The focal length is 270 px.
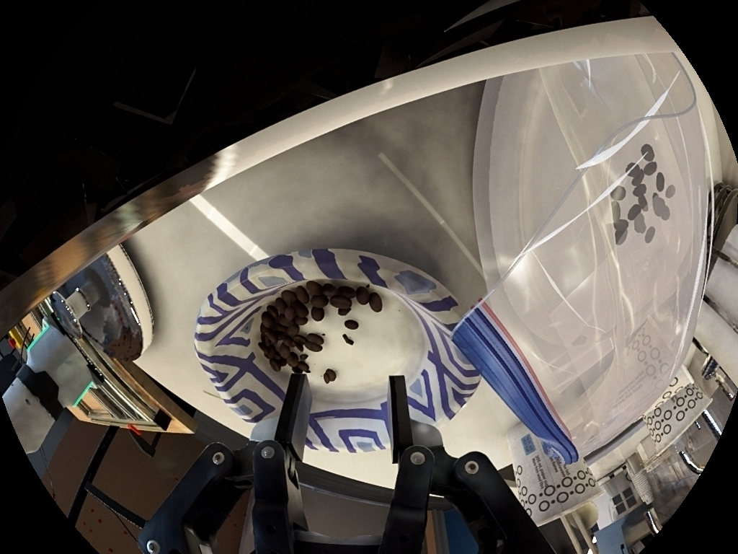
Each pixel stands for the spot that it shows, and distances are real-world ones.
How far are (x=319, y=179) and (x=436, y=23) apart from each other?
10.1cm

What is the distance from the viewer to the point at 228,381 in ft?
0.425

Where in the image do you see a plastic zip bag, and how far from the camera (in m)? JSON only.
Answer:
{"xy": [558, 230], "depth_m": 0.050}

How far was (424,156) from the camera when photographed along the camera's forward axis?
0.106 metres

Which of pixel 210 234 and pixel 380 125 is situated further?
pixel 210 234

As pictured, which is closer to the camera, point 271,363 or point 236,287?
point 236,287

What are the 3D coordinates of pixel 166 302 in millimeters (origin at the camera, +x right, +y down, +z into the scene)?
(-135, 17, 141)

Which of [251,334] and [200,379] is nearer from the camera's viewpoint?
[251,334]

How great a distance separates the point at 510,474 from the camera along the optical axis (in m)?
0.433

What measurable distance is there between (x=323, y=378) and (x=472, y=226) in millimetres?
128

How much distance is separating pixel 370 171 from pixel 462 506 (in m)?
0.146

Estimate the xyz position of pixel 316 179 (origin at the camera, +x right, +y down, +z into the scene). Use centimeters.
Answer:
(-2.3, -4.3, 11.0)

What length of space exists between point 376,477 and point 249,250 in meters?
0.319

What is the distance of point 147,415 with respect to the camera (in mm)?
358

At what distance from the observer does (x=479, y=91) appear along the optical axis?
0.294 ft

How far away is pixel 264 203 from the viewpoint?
0.114 meters

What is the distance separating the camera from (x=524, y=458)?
0.184 m

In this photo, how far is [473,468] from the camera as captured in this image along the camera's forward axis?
0.228 feet
